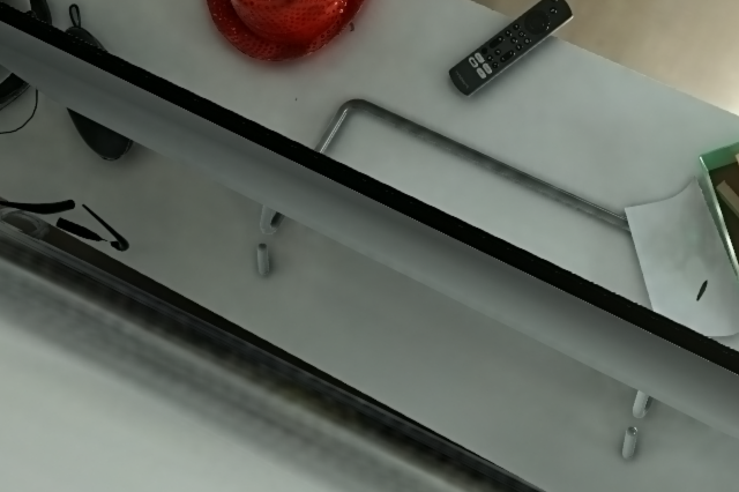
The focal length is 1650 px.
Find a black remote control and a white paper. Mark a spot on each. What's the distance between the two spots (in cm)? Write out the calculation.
Black remote control: pixel (523, 27), depth ≈ 186.0 cm
White paper: pixel (673, 276), depth ≈ 174.0 cm
Offset across the image ≈ 31.0 cm
Depth offset = 186.0 − 174.0 = 12.0 cm
Straight-line distance = √(offset across the image² + depth offset²) = √(31.0² + 12.0²) = 33.2 cm
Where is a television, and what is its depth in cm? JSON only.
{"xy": [370, 210], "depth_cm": 124.4}
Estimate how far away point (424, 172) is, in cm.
186.3
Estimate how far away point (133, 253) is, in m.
1.927
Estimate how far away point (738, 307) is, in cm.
170.6
